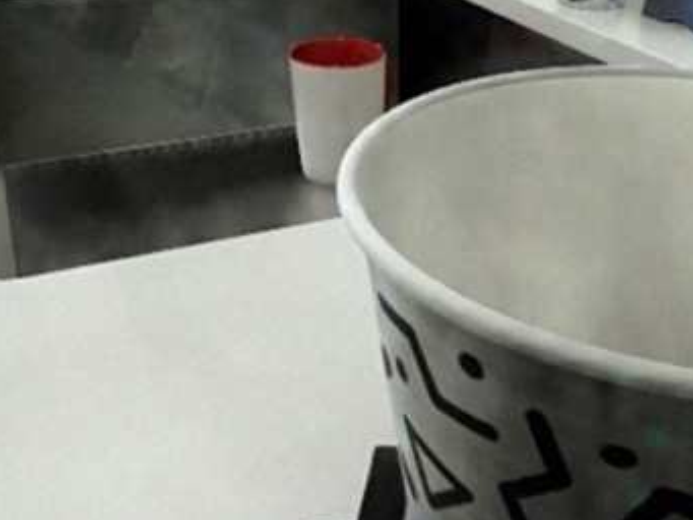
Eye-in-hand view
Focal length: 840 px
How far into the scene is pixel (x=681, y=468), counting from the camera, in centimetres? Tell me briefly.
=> Pixel (x=681, y=468) appears at a camera distance of 7.5 centimetres.
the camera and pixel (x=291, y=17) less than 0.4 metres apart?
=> no
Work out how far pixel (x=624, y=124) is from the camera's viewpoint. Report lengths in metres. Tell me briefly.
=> Pixel (x=624, y=124) lies at roughly 0.144 metres from the camera.
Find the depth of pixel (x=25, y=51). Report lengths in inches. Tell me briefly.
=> Seen from the camera, pixel (x=25, y=51) lies at a depth of 31.9 inches.
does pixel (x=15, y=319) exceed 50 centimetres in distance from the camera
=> no
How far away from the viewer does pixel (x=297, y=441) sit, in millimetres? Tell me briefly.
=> Along the camera's viewing axis, pixel (x=297, y=441) is 229 millimetres out.
